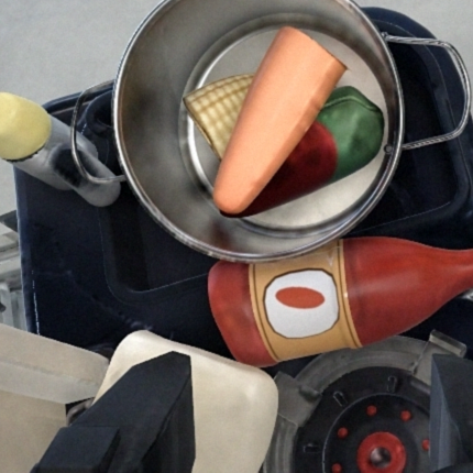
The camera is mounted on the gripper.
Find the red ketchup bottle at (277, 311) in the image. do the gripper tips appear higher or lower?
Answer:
Lower
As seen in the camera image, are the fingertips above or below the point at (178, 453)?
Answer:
Above
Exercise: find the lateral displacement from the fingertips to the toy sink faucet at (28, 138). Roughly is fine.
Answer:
Left 4 inches
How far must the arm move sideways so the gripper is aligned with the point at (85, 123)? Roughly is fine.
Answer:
Left 4 inches
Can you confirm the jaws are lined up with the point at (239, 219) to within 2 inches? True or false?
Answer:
True
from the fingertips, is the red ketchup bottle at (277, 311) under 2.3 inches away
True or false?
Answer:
False
